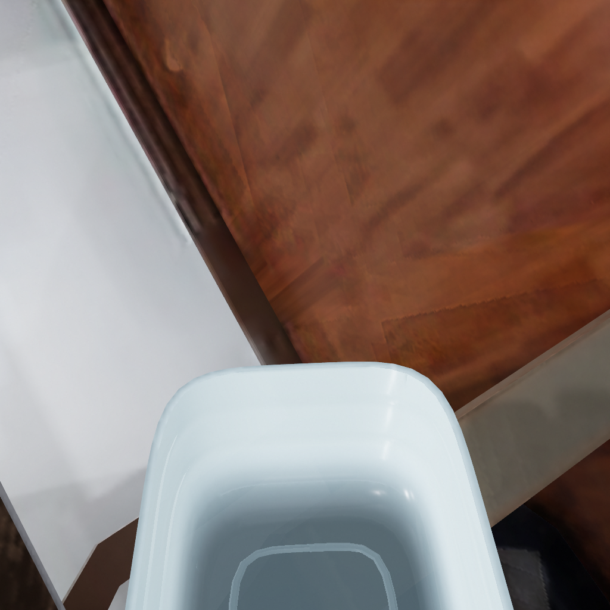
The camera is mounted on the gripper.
Point [542, 572] has a depth from the camera of 45.4 inches.
The scene depth at point [535, 518] is 44.9 inches.
From where the picture was taken, point [559, 582] is about 44.4 inches away.
In this image, the depth of point [531, 567] is roughly 46.2 inches.
Measured in 3D, the distance from point [542, 572] to point [559, 582] is 1.2 inches.
Relative to the camera, point [529, 519] sits at a depth of 45.2 inches.
